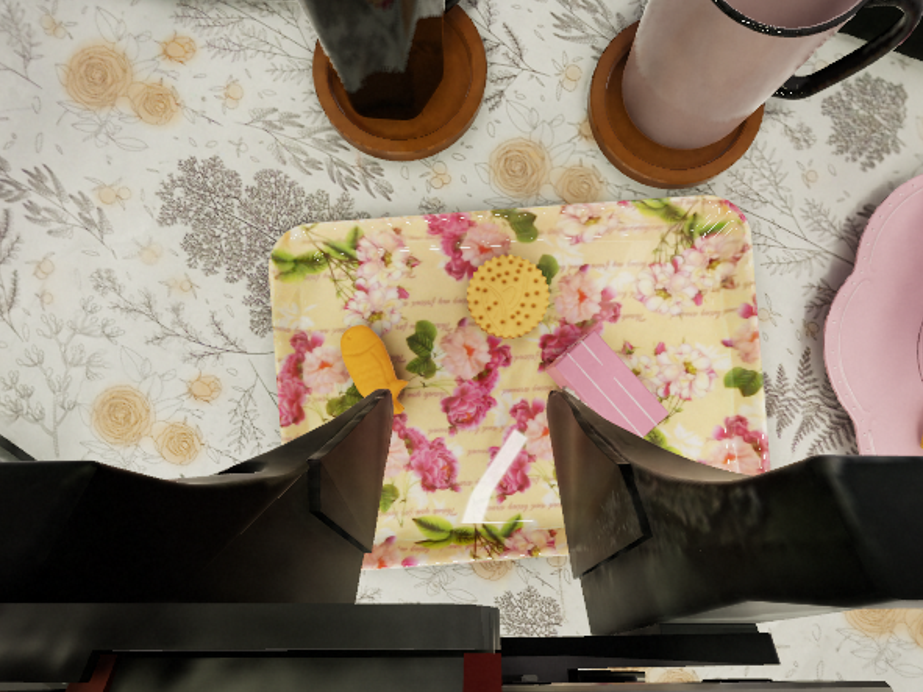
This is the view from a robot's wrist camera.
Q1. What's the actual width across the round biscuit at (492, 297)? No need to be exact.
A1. 5 centimeters.

